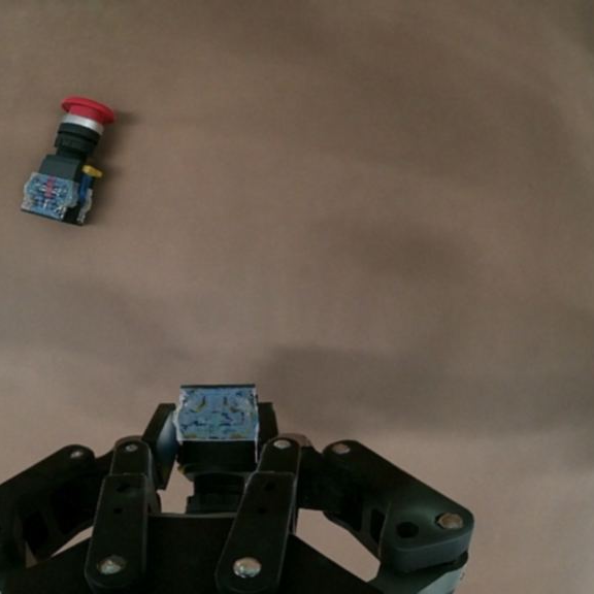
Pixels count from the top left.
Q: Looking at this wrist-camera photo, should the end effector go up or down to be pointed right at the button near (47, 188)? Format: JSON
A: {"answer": "up"}
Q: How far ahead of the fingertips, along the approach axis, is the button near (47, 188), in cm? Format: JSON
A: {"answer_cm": 5.1}
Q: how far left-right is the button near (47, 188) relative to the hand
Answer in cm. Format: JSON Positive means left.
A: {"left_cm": 10.8}
